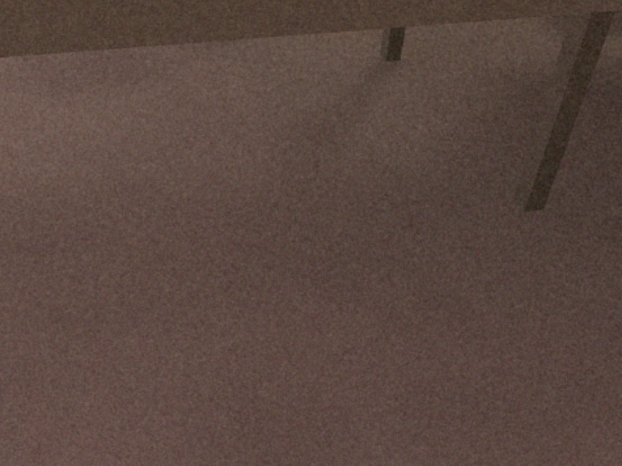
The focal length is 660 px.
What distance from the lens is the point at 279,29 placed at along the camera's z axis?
16.3cm

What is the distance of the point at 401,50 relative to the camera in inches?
76.58

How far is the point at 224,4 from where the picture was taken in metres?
0.155

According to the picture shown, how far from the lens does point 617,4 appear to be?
0.185 m

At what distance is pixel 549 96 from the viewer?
4.209 feet

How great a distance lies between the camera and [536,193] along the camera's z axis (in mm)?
1379

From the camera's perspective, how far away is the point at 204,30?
0.517 feet

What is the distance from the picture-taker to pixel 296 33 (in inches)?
6.47
